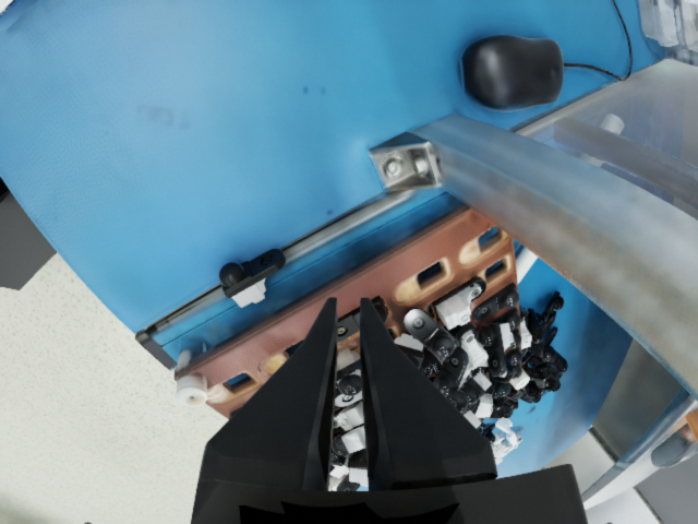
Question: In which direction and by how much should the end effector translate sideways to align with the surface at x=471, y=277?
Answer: The left/right gap between the gripper fingers and the surface at x=471, y=277 measures 11.0cm right.

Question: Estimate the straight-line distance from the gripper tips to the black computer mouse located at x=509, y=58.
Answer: The black computer mouse located at x=509, y=58 sits 22.1cm from the gripper's fingertips.

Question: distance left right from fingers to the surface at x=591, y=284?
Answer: The arm's lateral step to align the jaws with the surface at x=591, y=284 is 11.0cm right.

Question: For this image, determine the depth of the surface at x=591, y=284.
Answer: The camera sees the surface at x=591, y=284 at a depth of 13.2cm.

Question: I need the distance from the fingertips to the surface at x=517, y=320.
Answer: Right now, the surface at x=517, y=320 is 27.6cm from the gripper tips.

